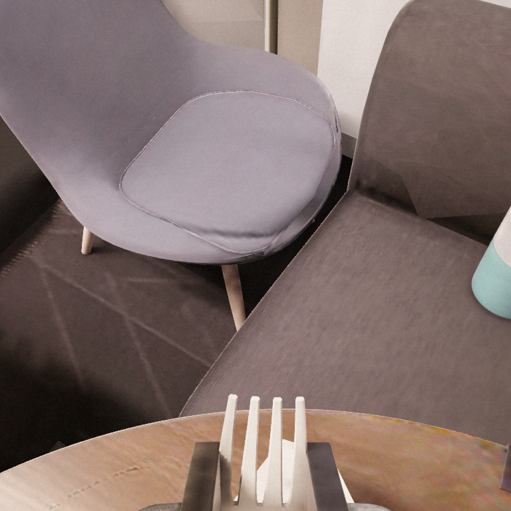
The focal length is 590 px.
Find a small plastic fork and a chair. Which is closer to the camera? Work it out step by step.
Small plastic fork: at (245, 496), depth ≈ 16.1 cm
Chair: at (130, 83), depth ≈ 148.8 cm
Comparison: 16.1 < 148.8
Closer to the camera: small plastic fork
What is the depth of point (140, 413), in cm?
146.1
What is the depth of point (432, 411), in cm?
102.3
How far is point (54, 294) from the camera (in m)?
1.662
